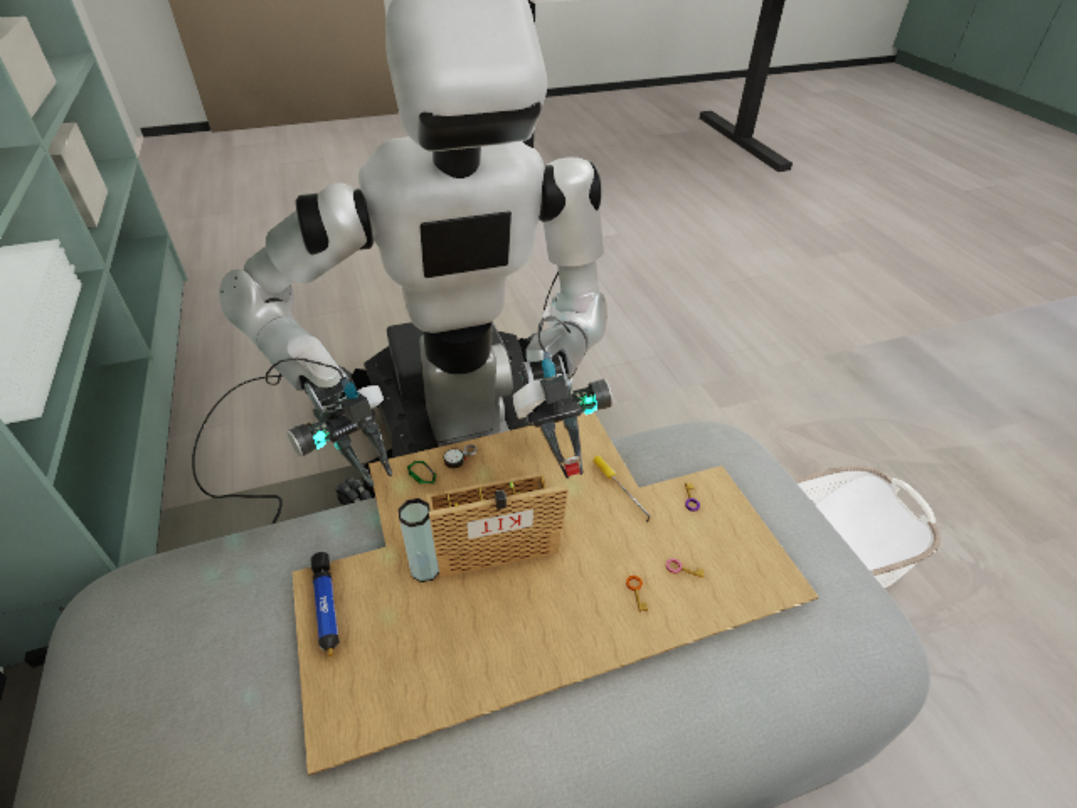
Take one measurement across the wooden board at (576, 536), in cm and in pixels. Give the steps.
Physical span: about 66.6 cm
Endpoints: (296, 634), (733, 482)
Span in pixels = sqrt((733 - 296)^2 + (634 - 482)^2) = 463 px
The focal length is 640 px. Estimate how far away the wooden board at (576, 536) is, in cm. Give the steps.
Depth = focal length * physical span / span in pixels = 640 * 66.6 / 463 = 92.1 cm
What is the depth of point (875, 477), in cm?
137.0
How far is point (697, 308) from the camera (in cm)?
205.0
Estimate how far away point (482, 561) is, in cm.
87.7
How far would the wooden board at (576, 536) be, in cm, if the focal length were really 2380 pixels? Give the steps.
Depth = focal length * physical span / span in pixels = 2380 * 66.6 / 463 = 342.3 cm
